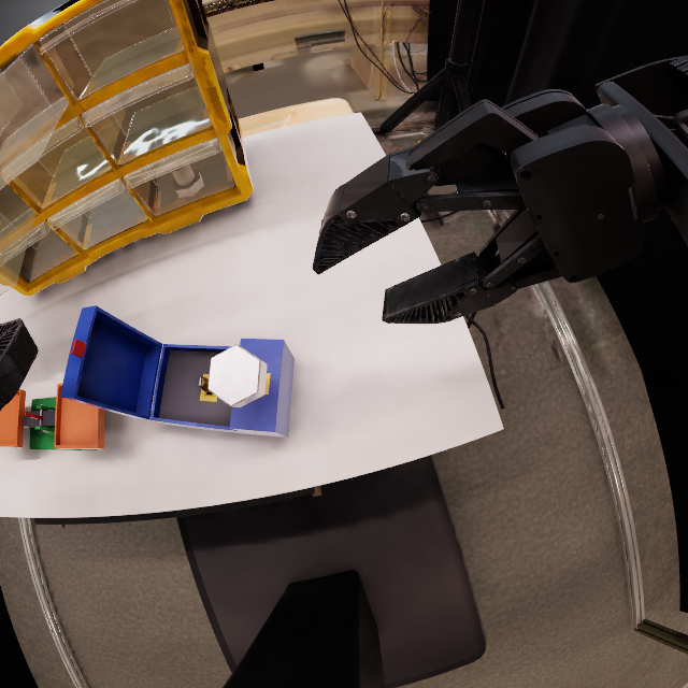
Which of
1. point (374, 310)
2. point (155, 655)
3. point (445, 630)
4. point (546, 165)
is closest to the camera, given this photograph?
point (546, 165)

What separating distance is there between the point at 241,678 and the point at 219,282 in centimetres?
44.2

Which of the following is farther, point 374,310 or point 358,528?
point 358,528

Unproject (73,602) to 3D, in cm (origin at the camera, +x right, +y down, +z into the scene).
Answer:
(-96.8, 92.6, 69.4)

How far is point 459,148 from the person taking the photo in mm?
114

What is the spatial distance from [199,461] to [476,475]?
781 mm

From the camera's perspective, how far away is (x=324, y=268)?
0.606ft

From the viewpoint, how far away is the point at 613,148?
79mm

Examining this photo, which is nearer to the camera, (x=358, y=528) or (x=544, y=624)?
(x=358, y=528)

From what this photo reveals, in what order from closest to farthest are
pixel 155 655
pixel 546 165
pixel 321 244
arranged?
pixel 546 165
pixel 321 244
pixel 155 655

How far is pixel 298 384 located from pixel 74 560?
1.22 metres

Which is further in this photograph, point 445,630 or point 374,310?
point 445,630

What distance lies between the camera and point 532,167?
0.317 ft

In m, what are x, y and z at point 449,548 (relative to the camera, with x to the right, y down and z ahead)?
(0.210, 0.406, 0.573)

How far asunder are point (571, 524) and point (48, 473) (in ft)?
3.96

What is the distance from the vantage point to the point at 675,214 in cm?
8.8

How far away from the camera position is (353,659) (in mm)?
249

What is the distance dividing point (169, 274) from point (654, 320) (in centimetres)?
129.3

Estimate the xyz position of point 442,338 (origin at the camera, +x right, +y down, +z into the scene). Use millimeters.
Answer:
(97, -6, 329)

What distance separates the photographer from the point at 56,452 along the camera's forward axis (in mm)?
298

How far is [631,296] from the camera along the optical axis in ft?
2.84

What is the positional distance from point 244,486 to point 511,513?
82.9 centimetres

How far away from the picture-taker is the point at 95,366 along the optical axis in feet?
0.78
